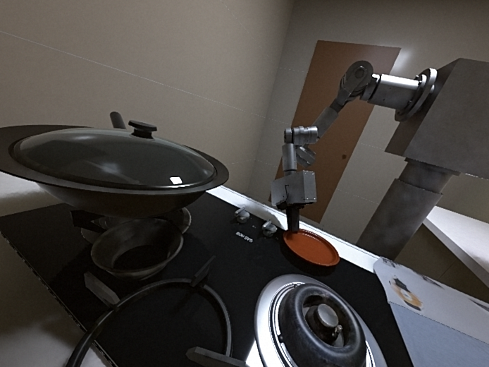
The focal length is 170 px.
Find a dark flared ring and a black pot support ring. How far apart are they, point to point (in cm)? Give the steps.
Dark flared ring: at (108, 250), depth ~ 28.3 cm
Black pot support ring: at (224, 366), depth ~ 17.4 cm
Offset in the image plane ~ 22.8 cm
Depth offset = 28.3 - 17.4 = 10.9 cm
Straight-line distance = sqrt(offset in the image plane**2 + depth offset**2) = sqrt(22.8**2 + 10.9**2) = 25.3 cm
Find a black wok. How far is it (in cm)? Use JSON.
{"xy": [96, 200], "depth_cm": 22.6}
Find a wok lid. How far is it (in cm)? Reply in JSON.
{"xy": [74, 152], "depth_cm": 22.9}
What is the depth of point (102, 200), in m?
0.23
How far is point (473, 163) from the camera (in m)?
0.55
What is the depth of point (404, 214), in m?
0.66
